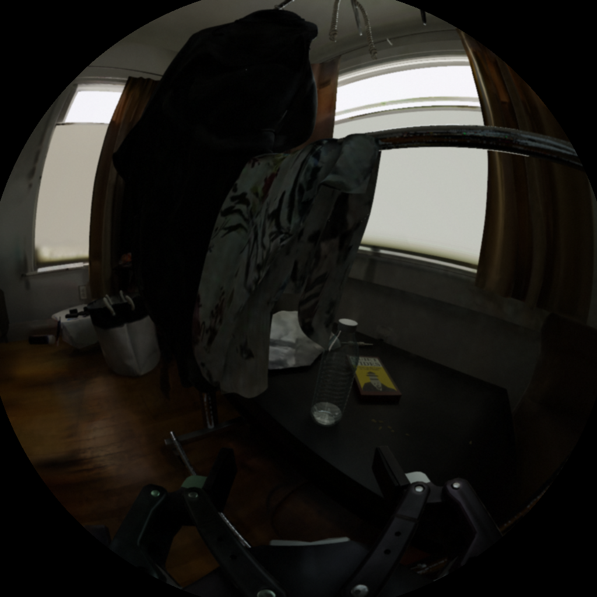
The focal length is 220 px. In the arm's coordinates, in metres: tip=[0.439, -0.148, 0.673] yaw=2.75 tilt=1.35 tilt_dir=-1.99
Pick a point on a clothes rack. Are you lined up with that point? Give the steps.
Clothes rack: at (400, 141)
Going straight down, the gripper lands at: (270, 559)
Offset right in the image ≈ 0.055 m
Offset up in the image ≈ 0.074 m
Image right, in the arm's axes = (cos(yaw), sin(yaw)) = (cos(2.75), sin(2.75)) = (-0.924, 0.382)
Image up, in the arm's axes = (-sin(yaw), cos(yaw)) = (-0.382, -0.924)
Move = offset right · image right + offset up · image up = 0.055 · (-0.924, 0.382) + 0.074 · (-0.382, -0.924) = (-0.079, -0.047) m
Target = tip + move = (0.439, -0.148) + (-0.079, -0.047) = (0.360, -0.195) m
Length of the move = √((-0.079)² + (-0.047)²) = 0.092 m
Lined up (within 0.02 m)? 0.092 ≥ 0.02, so no
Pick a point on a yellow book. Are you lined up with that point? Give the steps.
Yellow book: at (368, 385)
Going straight down, the gripper lands at: (270, 559)
Offset right in the image ≈ 0.181 m
Offset up in the image ≈ 0.304 m
Image right, in the arm's axes = (cos(yaw), sin(yaw)) = (cos(2.75), sin(2.75)) = (-0.924, 0.382)
Image up, in the arm's axes = (-sin(yaw), cos(yaw)) = (-0.382, -0.924)
Move = offset right · image right + offset up · image up = 0.181 · (-0.924, 0.382) + 0.304 · (-0.382, -0.924) = (-0.283, -0.212) m
Target = tip + move = (0.439, -0.148) + (-0.283, -0.212) = (0.156, -0.360) m
Length of the move = √((-0.283)² + (-0.212)²) = 0.354 m
Lined up (within 0.02 m)? 0.354 ≥ 0.02, so no
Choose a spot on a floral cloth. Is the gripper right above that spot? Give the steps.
Floral cloth: at (242, 255)
Going straight down, the gripper lands at: (270, 559)
Offset right in the image ≈ -0.083 m
Offset up in the image ≈ 0.158 m
Image right, in the arm's axes = (cos(yaw), sin(yaw)) = (cos(2.75), sin(2.75)) = (-0.924, 0.382)
Image up, in the arm's axes = (-sin(yaw), cos(yaw)) = (-0.382, -0.924)
Move = offset right · image right + offset up · image up = -0.083 · (-0.924, 0.382) + 0.158 · (-0.382, -0.924) = (0.016, -0.178) m
Target = tip + move = (0.439, -0.148) + (0.016, -0.178) = (0.455, -0.326) m
Length of the move = √(0.016² + (-0.178)²) = 0.179 m
Lined up (within 0.02 m)? 0.179 ≥ 0.02, so no
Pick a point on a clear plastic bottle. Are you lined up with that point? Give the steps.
Clear plastic bottle: at (339, 357)
Going straight down, the gripper lands at: (270, 559)
Offset right in the image ≈ 0.061 m
Offset up in the image ≈ 0.187 m
Image right, in the arm's axes = (cos(yaw), sin(yaw)) = (cos(2.75), sin(2.75)) = (-0.924, 0.382)
Image up, in the arm's axes = (-sin(yaw), cos(yaw)) = (-0.382, -0.924)
Move = offset right · image right + offset up · image up = 0.061 · (-0.924, 0.382) + 0.187 · (-0.382, -0.924) = (-0.128, -0.149) m
Target = tip + move = (0.439, -0.148) + (-0.128, -0.149) = (0.311, -0.297) m
Length of the move = √((-0.128)² + (-0.149)²) = 0.196 m
Lined up (within 0.02 m)? 0.196 ≥ 0.02, so no
